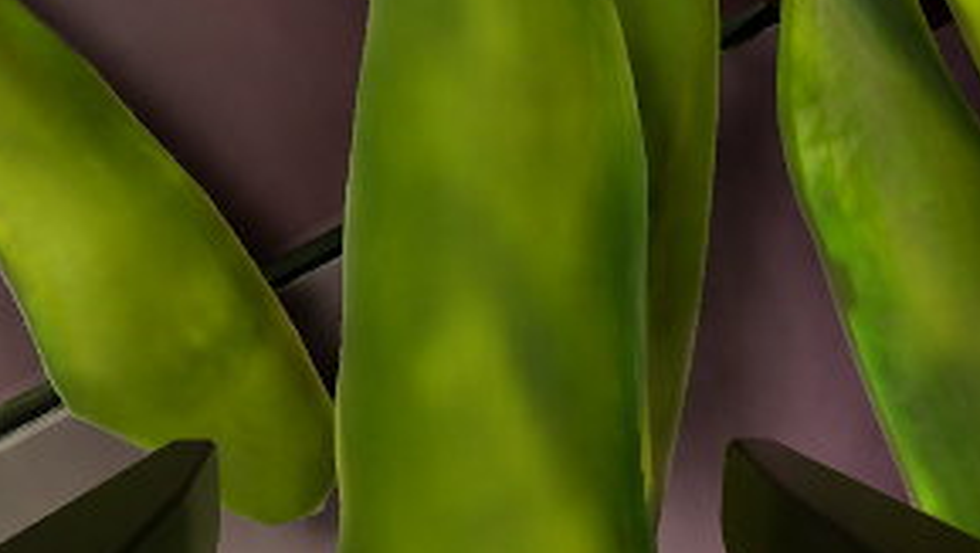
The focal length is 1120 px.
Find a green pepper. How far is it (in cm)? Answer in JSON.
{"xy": [527, 55], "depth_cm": 9.5}
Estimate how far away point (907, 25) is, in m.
0.144
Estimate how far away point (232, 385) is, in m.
0.133
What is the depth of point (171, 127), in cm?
15.3
